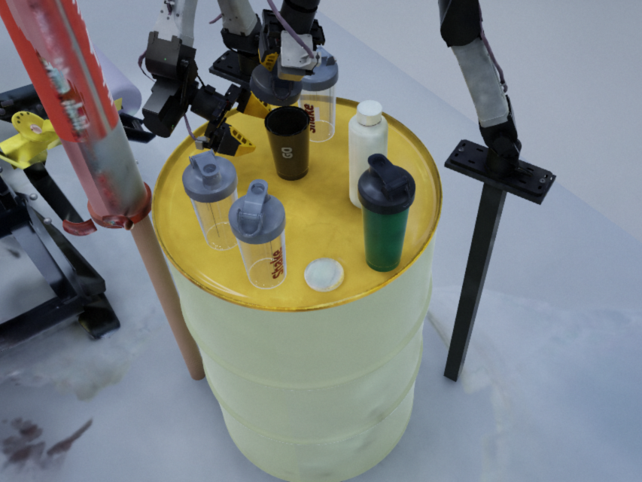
From the camera's viewpoint, the closer of the black shaker seen at <292, 163> and the red cylindrical post seen at <49, 53> is the red cylindrical post.
The distance of pixel <86, 193> from the clear shaker seen at <260, 259> is about 0.49 m.
The image puts the green shaker seen at <379, 248> at a depth of 1.18 m.
